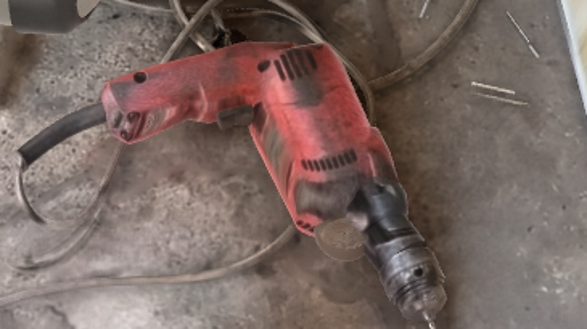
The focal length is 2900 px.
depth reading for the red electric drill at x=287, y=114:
2.15 m.
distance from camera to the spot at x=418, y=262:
2.11 m.
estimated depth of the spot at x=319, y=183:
2.12 m.
